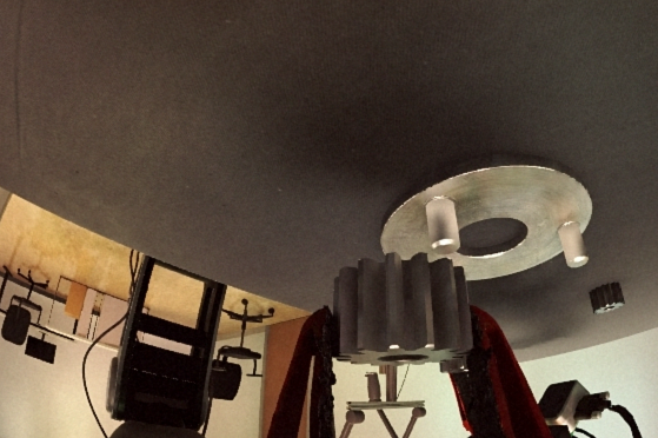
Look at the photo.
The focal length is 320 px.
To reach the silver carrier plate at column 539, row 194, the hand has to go right.
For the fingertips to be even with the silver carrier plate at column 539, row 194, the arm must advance 6.6 cm.
